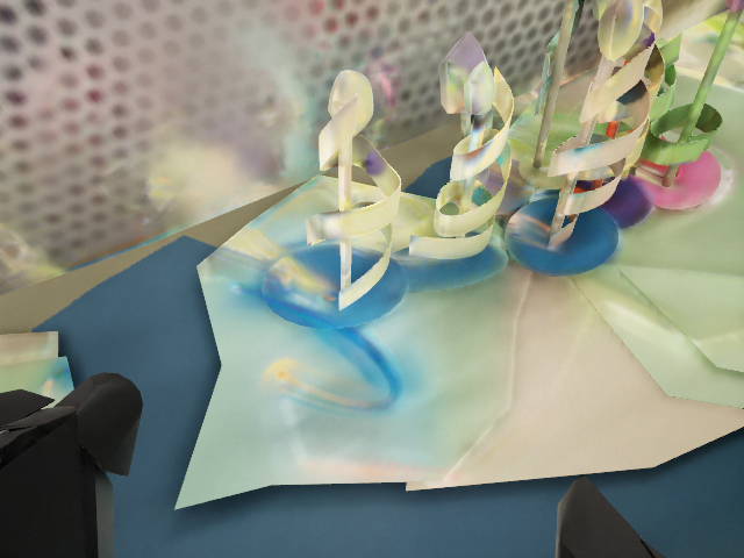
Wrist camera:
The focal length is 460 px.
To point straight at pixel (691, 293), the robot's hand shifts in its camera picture up.
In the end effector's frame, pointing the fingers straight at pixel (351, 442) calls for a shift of 3 mm to the left and 25 mm down.
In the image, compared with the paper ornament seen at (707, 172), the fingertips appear lower.
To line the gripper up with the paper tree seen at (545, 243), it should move 89 mm to the right and 52 mm up.
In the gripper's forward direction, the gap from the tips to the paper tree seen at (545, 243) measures 138 mm.
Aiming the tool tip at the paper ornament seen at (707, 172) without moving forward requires 179 mm to the right and 88 mm up.
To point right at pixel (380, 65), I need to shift 9 mm to the right and 147 mm up.
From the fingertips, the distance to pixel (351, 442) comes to 91 mm.
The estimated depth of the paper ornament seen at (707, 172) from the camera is 240 mm.
